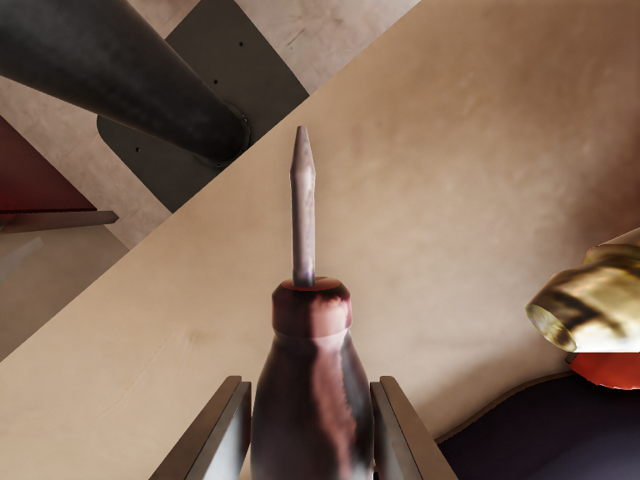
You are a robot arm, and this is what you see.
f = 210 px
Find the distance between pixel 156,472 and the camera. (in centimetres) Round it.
4 centimetres.
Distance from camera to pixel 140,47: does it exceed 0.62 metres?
No.
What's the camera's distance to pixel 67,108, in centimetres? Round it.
100 centimetres.
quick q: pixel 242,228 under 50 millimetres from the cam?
No.
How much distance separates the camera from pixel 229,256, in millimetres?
97 millimetres.
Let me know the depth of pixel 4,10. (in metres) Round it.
0.17 metres.
